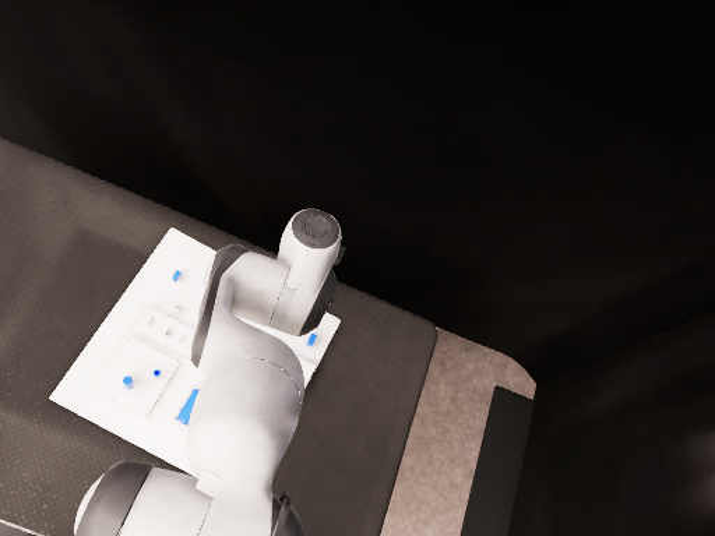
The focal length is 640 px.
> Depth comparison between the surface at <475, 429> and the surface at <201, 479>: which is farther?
the surface at <475, 429>
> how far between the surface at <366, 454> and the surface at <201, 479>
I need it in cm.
64.5 cm
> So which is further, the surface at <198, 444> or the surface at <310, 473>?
the surface at <310, 473>
